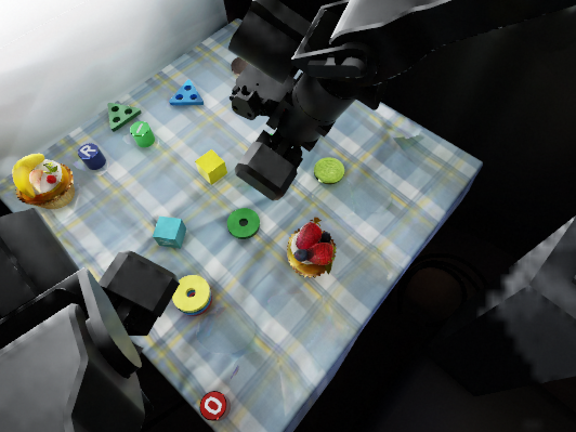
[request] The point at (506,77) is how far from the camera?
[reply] 86.6 centimetres.
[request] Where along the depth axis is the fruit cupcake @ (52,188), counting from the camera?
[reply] 54.8 centimetres.
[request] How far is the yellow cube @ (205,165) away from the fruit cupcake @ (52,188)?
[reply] 19.6 centimetres.
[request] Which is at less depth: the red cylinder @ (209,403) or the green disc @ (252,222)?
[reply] The red cylinder.
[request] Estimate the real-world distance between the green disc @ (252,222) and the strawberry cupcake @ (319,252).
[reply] 12.6 centimetres.
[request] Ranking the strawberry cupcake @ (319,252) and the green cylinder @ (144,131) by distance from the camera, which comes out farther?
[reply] The green cylinder.
